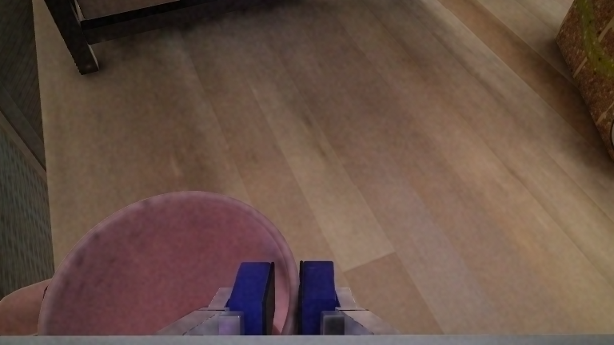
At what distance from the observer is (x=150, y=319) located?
0.682 ft

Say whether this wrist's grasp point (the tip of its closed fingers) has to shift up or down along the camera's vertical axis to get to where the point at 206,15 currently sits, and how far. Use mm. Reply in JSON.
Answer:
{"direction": "up", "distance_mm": 170}

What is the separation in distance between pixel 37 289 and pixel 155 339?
75mm

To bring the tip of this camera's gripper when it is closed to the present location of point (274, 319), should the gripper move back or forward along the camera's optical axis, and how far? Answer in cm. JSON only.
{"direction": "forward", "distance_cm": 5.5}

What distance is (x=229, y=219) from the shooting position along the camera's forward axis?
168mm

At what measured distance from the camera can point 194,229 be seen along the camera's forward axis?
0.178 m

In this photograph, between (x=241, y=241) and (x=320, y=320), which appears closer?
(x=320, y=320)

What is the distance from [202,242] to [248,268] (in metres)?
0.039

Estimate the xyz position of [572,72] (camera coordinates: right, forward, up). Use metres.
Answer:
(0.214, 0.367, 0.081)

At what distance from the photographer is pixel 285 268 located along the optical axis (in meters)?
0.148

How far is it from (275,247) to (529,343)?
0.085 m

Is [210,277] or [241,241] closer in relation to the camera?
[241,241]

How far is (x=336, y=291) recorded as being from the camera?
0.461 ft

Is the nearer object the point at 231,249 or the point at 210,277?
the point at 231,249

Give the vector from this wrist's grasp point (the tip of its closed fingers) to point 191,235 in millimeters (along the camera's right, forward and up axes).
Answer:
(-39, 16, 16)

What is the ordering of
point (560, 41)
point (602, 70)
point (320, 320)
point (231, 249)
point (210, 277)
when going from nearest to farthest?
point (320, 320) < point (231, 249) < point (210, 277) < point (602, 70) < point (560, 41)

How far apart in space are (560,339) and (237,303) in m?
0.081

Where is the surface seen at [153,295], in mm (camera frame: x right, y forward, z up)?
(-67, 200, -54)

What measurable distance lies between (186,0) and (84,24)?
8.0cm

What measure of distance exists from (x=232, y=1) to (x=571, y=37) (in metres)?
0.278

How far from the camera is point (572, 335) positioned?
0.314ft

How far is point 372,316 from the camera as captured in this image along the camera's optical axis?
123 mm

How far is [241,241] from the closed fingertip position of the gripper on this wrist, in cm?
2.6

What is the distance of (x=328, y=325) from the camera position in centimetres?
12.6

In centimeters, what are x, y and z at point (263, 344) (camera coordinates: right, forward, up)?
(-0.9, 9.1, -3.4)

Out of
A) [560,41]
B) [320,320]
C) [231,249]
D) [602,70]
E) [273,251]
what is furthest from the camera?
[560,41]

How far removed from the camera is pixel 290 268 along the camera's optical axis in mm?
144
